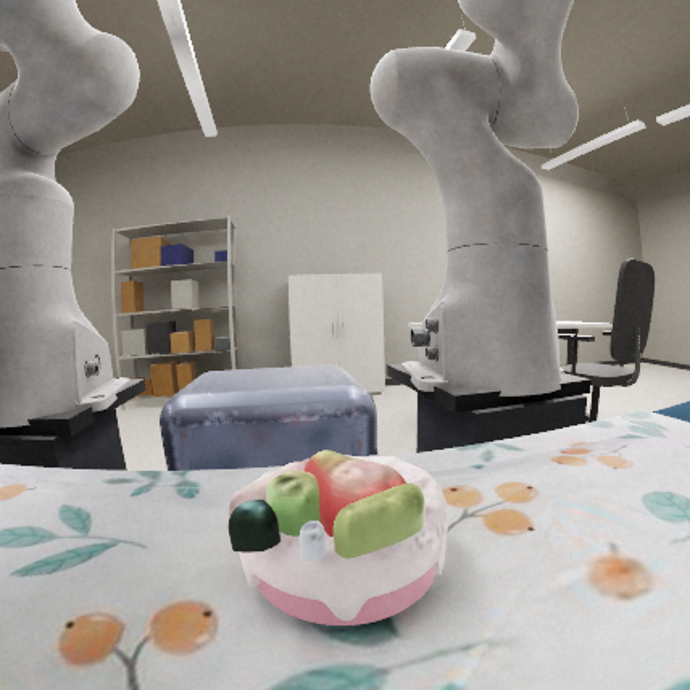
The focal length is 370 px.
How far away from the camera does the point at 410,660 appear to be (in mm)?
68

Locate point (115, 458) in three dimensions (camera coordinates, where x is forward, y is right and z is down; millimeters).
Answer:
(351, -262, 126)

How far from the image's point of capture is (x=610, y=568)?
0.086 metres

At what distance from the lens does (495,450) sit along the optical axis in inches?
8.17

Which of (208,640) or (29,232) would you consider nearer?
(208,640)

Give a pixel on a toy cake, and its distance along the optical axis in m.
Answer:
(339, 558), 0.077 m

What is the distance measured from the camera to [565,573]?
0.091m

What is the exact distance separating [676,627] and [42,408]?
0.413 metres

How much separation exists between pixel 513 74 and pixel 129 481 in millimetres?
473

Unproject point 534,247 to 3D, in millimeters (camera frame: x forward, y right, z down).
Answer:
(312, 179, -94)

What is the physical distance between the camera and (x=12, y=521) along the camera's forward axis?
0.365 feet

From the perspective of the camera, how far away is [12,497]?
0.132 meters

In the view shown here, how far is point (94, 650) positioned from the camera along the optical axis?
6.0 centimetres

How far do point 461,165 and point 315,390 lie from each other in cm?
25.9

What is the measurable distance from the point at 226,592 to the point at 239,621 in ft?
0.048

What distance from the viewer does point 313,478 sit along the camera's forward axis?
0.312ft

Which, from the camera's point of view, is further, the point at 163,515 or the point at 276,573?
the point at 163,515

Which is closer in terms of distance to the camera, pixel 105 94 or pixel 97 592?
pixel 97 592
